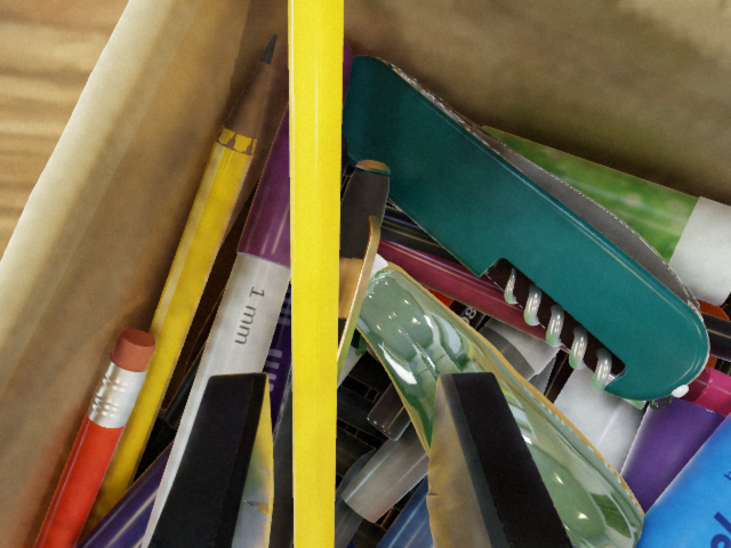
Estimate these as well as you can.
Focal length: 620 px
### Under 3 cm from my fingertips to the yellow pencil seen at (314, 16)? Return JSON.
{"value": false}

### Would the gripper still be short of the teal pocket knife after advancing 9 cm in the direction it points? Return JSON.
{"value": false}

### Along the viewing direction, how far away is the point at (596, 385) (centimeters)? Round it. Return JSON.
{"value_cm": 11}

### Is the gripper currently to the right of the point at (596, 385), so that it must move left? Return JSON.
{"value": false}

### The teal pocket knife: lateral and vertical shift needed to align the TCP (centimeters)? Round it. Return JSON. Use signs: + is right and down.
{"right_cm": 4, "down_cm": -1}

